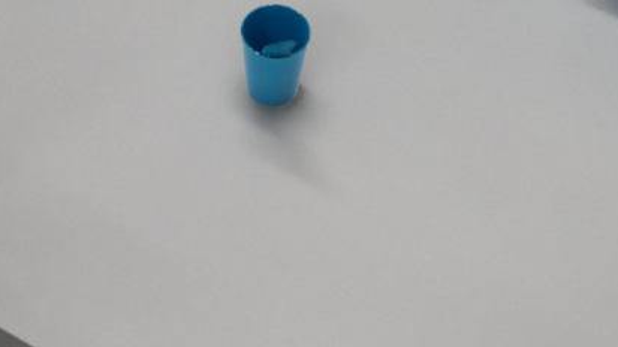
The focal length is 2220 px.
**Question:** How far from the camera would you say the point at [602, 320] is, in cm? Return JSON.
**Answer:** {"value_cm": 126}

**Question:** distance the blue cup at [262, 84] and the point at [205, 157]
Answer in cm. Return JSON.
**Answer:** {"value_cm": 5}

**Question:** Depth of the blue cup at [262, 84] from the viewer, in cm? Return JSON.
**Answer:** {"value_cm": 132}

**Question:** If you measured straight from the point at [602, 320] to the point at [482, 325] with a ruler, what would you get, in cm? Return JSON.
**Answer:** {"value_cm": 7}

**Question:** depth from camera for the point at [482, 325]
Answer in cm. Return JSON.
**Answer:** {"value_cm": 126}

